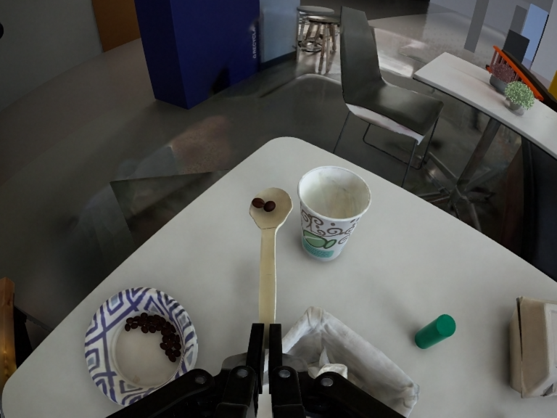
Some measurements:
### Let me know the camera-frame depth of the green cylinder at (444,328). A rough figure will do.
about 10 inches

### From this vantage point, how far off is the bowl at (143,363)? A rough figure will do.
about 11 inches

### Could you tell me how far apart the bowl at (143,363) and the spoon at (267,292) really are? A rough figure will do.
about 10 inches

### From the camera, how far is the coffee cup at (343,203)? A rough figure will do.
about 15 inches

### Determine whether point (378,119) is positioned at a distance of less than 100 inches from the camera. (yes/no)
yes

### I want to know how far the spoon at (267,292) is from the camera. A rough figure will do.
about 7 inches

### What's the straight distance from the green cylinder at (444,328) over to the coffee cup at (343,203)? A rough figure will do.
about 8 inches

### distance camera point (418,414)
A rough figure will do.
about 10 inches

